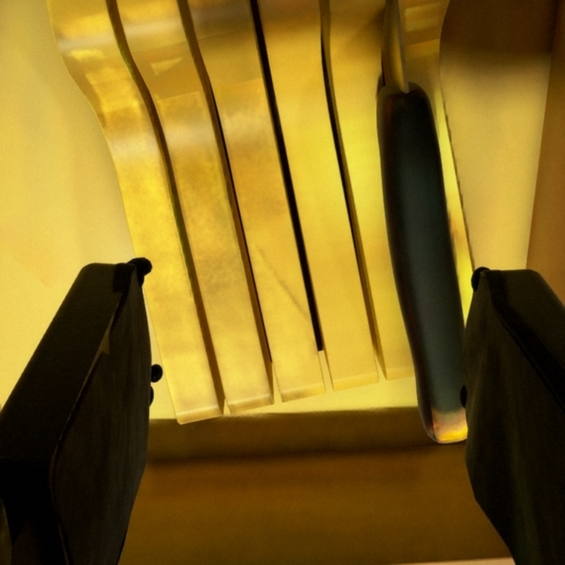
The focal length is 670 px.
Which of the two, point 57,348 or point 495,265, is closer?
point 57,348

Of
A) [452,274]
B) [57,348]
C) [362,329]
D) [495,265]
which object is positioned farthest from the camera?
[495,265]

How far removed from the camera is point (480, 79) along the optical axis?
289 millimetres

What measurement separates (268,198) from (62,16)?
0.099 metres

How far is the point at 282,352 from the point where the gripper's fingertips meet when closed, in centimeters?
19.1

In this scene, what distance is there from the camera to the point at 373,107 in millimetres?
266

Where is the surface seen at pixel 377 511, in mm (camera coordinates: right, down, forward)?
(44, 106, 310)

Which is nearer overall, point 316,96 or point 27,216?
point 316,96

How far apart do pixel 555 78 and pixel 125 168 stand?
0.183 metres

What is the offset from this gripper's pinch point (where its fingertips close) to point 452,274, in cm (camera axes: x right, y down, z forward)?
(5.9, -1.1, 15.6)

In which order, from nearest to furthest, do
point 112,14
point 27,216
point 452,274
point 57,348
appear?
point 57,348
point 112,14
point 452,274
point 27,216

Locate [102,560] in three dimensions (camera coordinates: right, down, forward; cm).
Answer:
(-1.7, 2.6, 6.3)

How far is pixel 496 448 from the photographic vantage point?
72 mm

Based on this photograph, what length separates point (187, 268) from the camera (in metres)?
0.276

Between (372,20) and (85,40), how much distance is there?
0.320 ft

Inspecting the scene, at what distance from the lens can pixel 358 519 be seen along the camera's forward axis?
0.306 meters

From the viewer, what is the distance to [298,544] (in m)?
0.293

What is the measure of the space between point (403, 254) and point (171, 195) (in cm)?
9.6

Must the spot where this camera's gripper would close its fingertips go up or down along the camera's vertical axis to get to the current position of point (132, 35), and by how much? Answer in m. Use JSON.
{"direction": "up", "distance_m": 0.089}

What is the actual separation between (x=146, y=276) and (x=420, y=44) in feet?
0.459

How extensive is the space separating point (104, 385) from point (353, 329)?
21.8cm

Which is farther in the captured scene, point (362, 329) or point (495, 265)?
point (495, 265)

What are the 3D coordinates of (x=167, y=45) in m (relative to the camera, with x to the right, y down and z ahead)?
(-0.039, -0.080, 0.225)

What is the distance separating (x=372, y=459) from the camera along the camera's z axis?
0.347 metres

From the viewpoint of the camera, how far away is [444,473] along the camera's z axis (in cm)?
33.5

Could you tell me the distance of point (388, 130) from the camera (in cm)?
23.5

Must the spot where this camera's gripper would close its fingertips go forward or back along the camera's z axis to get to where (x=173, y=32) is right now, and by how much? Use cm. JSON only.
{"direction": "forward", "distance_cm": 13.3}
